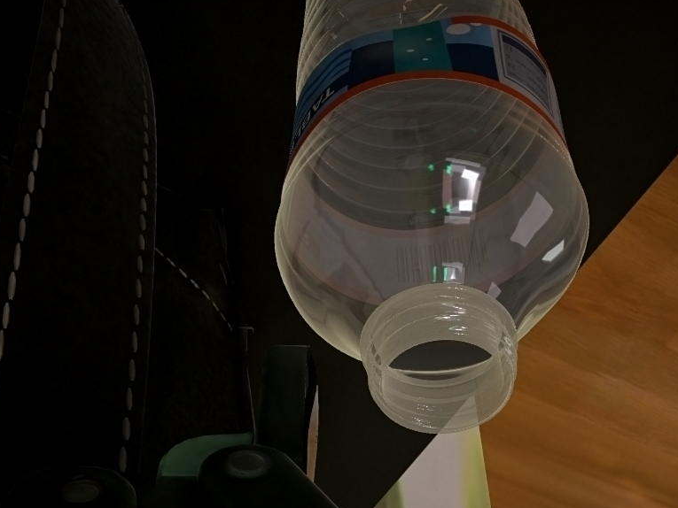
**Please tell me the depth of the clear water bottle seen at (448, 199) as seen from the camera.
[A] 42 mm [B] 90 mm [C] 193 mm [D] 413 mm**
C

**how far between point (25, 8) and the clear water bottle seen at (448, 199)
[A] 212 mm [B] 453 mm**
A

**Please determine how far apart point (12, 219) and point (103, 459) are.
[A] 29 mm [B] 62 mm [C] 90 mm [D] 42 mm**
D

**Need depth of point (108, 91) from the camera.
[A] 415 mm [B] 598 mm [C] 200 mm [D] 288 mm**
C

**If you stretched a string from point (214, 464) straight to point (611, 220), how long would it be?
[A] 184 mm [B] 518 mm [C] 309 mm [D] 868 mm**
C

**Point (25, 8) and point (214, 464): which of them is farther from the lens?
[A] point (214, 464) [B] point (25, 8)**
B

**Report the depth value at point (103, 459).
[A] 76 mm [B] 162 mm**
B

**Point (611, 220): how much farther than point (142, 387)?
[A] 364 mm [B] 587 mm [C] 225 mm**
C

